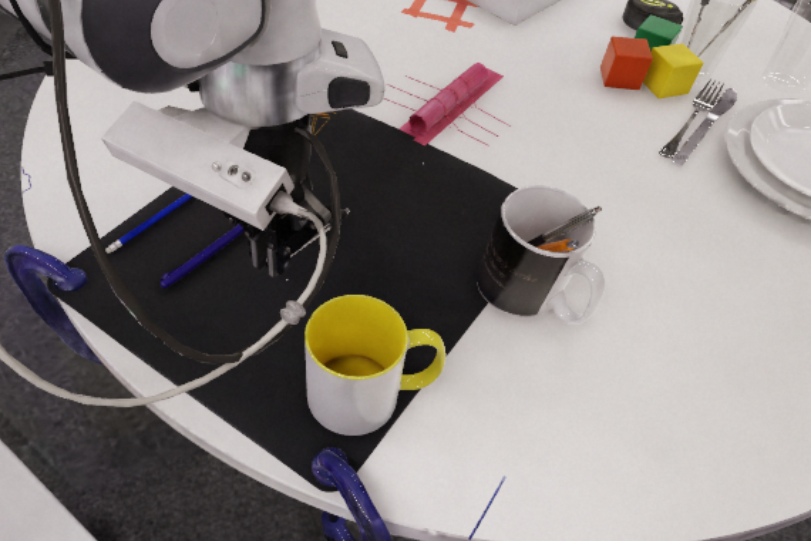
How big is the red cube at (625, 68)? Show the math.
True size ~ 6.5 cm
Edge pixels: (624, 88), (628, 38)
Size in pixels = sqrt((628 - 624)**2 + (88 - 38)**2) = 50 px
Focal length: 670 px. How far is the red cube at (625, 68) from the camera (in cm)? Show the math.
Distance from the camera = focal length * true size / size in pixels = 670 * 6.5 / 50 = 87.1 cm
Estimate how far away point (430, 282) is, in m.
0.69
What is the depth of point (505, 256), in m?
0.62
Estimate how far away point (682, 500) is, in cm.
56.0
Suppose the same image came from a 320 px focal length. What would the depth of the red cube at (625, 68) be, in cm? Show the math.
Distance from the camera = focal length * true size / size in pixels = 320 * 6.5 / 50 = 41.6 cm
